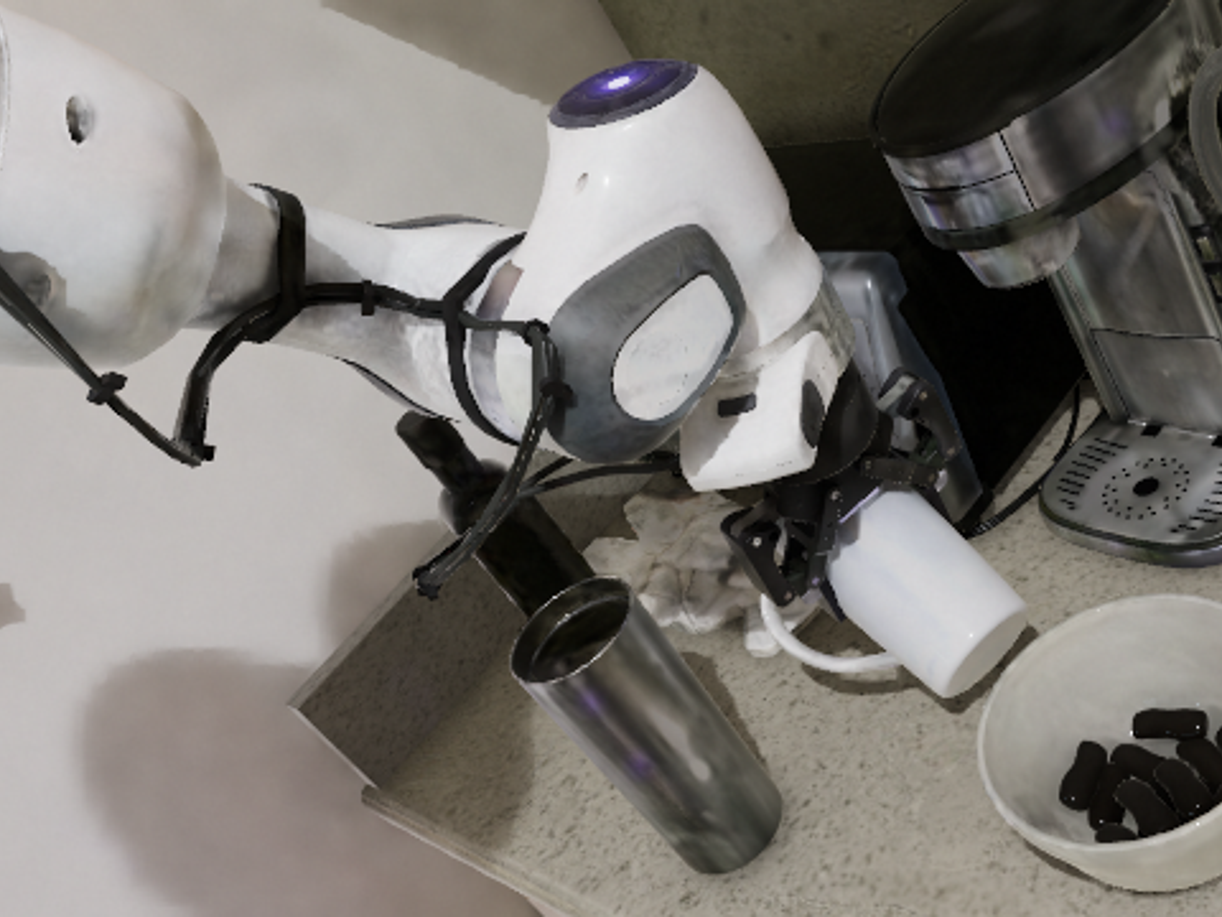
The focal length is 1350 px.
depth from camera for the white mug near (892, 587)
Around 29.9 inches.
Width of the steel tumbler please.
Around 2.9 inches.
What is the longest dimension of the steel tumbler?
Around 7.8 inches.
How far is the bowl near (1207, 638) away from the steel tumbler near (711, 790)?
Around 11.4 inches.
